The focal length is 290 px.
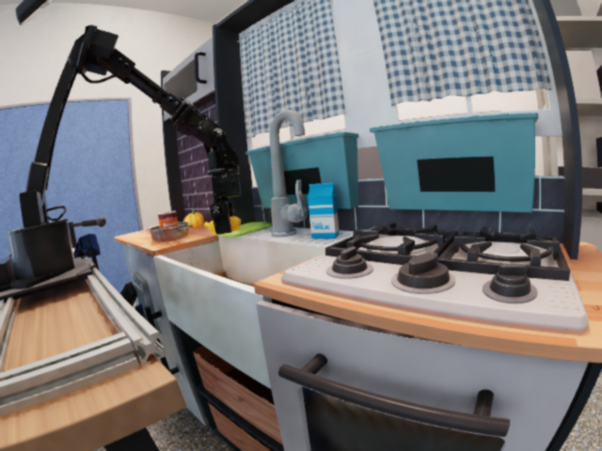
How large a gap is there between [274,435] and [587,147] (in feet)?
6.58

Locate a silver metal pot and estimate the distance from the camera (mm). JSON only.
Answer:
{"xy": [183, 228], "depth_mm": 611}

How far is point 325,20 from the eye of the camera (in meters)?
0.47

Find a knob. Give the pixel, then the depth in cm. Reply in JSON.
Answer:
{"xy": [520, 285], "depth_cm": 17.7}

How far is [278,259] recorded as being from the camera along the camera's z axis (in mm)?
528

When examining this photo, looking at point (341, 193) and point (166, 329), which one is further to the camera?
point (166, 329)

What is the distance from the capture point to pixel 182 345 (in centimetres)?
58.2

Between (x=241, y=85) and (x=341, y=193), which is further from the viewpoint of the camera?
(x=241, y=85)

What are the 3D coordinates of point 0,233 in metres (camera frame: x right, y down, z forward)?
(-1.722, 0.046, 1.053)

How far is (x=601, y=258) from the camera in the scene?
0.731 ft

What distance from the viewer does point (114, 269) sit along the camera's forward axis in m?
1.64

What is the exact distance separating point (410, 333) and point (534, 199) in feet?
0.99

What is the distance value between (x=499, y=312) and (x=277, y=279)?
0.751 feet

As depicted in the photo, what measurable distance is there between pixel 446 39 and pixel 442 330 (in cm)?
41.1

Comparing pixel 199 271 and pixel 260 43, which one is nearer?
pixel 199 271

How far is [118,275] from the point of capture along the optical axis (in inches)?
65.53

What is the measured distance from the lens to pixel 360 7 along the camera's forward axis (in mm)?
429

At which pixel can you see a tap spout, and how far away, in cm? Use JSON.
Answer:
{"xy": [275, 160], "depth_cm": 54.6}

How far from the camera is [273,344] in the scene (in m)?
0.30

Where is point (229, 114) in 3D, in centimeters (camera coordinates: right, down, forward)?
(-16.9, -26.6, 65.4)
